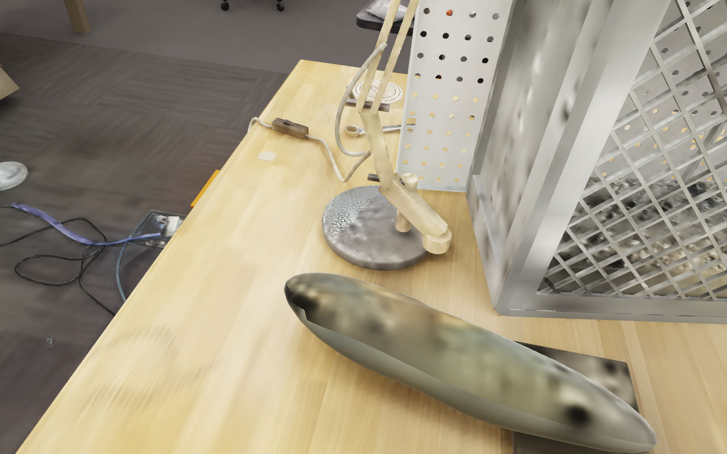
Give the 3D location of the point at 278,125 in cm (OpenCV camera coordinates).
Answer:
(-13.5, -16.1, 77.7)

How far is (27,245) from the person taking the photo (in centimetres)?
158.0

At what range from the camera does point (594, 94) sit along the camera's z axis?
358mm

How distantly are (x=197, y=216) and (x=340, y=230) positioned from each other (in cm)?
18.6

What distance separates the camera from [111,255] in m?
1.569

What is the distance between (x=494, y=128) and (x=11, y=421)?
1.277 metres

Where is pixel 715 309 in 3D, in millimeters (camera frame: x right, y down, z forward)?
(380, 88, 529)

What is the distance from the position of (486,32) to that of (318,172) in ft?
0.969

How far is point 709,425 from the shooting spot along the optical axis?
0.454 m

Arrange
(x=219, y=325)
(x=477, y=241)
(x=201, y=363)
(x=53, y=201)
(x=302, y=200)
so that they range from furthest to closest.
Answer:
(x=53, y=201), (x=302, y=200), (x=477, y=241), (x=219, y=325), (x=201, y=363)

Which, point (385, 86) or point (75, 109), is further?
point (75, 109)

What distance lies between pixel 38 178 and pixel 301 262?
1.717 m

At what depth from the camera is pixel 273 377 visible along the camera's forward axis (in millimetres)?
464

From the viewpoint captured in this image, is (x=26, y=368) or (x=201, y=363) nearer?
(x=201, y=363)

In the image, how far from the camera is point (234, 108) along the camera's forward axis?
232.0 centimetres

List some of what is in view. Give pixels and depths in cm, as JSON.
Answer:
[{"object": "desk lamp", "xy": [381, 226], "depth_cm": 61.0}, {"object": "inline cord switch", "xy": [284, 128], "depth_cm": 77.5}]

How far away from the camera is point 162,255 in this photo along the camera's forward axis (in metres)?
0.573

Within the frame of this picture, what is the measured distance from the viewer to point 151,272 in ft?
1.811
